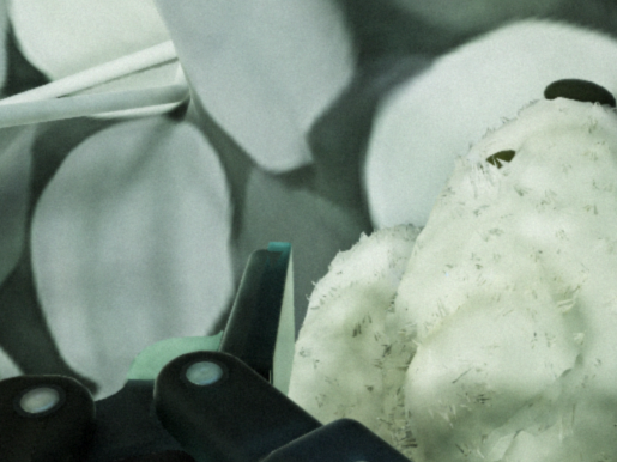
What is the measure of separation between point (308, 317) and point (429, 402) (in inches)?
3.19

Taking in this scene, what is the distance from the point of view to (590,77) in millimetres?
200

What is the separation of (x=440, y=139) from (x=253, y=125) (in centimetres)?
5.8

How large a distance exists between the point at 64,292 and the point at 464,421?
0.720 feet

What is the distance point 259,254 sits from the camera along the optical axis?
151 mm

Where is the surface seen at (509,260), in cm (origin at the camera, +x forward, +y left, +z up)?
(12.9, -2.8, -0.4)

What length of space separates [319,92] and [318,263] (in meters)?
0.044

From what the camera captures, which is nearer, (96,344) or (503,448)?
(503,448)

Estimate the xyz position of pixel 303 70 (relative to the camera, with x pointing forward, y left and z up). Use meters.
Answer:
(0.226, 0.001, 0.039)

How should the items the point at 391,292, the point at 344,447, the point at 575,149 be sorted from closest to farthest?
1. the point at 344,447
2. the point at 575,149
3. the point at 391,292

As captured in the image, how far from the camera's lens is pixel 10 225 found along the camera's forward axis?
348mm

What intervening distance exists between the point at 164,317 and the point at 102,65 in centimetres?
10.6

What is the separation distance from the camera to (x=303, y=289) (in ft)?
0.822

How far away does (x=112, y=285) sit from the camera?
296mm

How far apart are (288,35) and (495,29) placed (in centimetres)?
5.1

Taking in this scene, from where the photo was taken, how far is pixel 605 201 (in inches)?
5.44

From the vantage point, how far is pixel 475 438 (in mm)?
119

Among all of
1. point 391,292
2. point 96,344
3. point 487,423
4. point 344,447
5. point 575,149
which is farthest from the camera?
point 96,344

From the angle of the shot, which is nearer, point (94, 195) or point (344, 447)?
point (344, 447)

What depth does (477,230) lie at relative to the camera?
0.136 meters

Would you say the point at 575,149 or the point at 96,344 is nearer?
the point at 575,149

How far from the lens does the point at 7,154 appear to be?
0.362 metres

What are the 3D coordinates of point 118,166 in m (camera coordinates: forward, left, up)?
(0.308, 0.062, 0.021)
